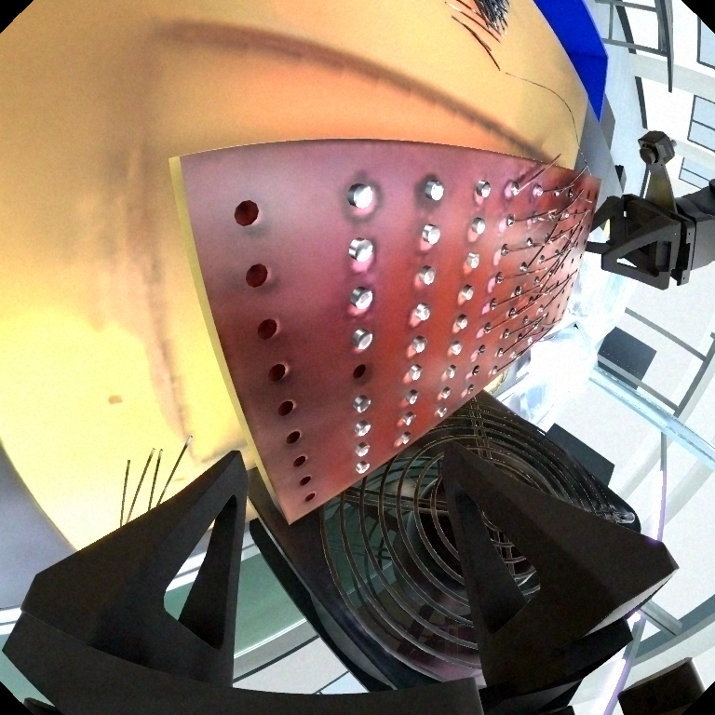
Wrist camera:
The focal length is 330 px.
lens-to-red perforated board located at (326, 274) distance: 3.4 inches.
depth of pixel (290, 625): 18.7 inches.
sensor-to-pixel (344, 647) distance: 4.9 inches.
